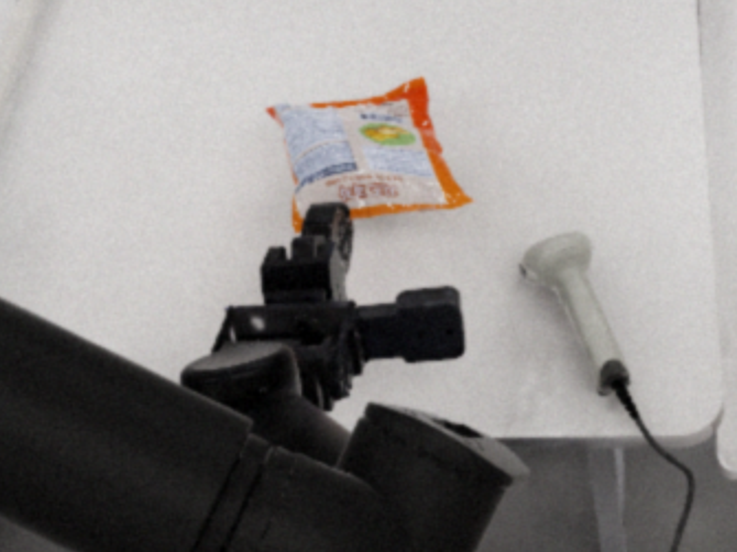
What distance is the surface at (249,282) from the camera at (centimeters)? 134 cm
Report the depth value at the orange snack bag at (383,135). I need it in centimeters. 124 cm
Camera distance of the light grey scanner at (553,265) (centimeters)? 119 cm
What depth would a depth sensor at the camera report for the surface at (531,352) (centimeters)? 124 cm
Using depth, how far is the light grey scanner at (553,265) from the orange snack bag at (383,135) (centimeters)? 20 cm
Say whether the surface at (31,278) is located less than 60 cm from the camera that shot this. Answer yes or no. no
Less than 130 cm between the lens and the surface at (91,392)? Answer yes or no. yes
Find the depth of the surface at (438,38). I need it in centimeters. 146 cm
